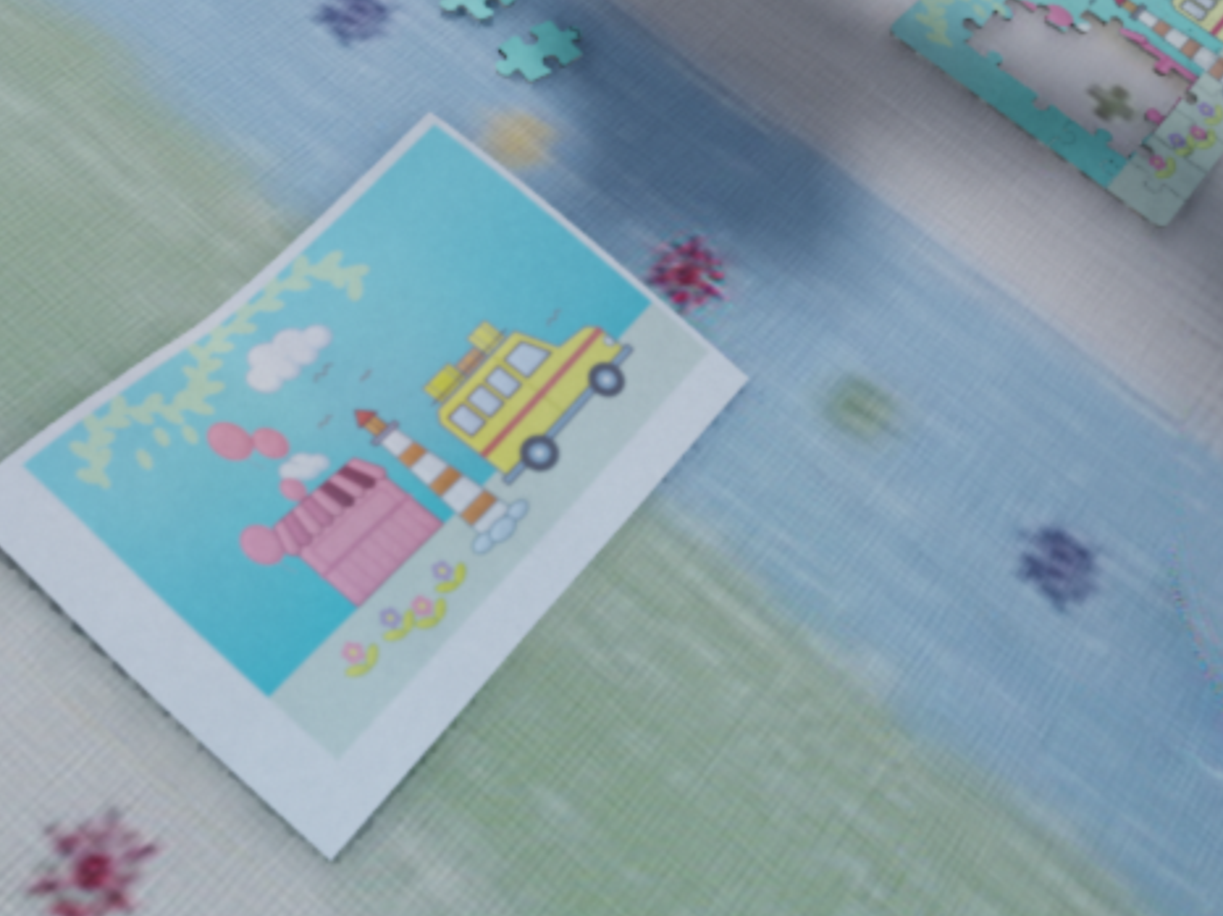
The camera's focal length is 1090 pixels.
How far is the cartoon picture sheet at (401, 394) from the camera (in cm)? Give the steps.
Actual size: about 15.0 cm
Endpoints: (139, 683), (564, 215)
Size in pixels = sqrt((564 - 139)^2 + (683 - 215)^2) = 632 px
Distance from the camera = focal length * actual size / size in pixels = 1090 * 15.0 / 632 = 25.9 cm
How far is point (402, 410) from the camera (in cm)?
25.7
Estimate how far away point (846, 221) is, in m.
0.301
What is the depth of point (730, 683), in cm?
24.3
